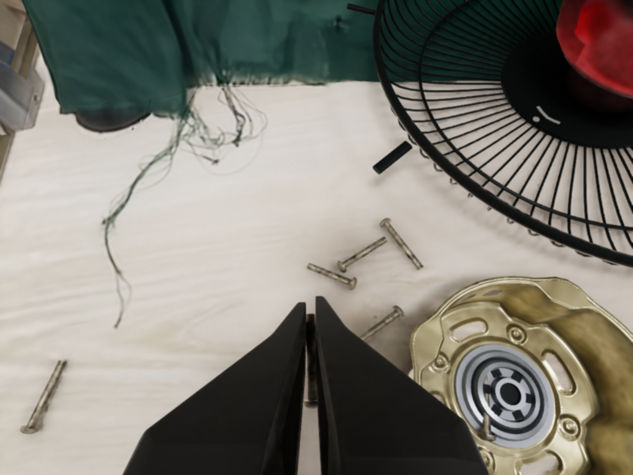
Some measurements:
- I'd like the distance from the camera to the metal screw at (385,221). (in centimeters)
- 17.8 centimetres from the camera.
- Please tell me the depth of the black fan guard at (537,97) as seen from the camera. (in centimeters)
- Its depth is about 21.3 centimetres.
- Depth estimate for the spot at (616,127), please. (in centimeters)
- Depth: 19.9 centimetres.
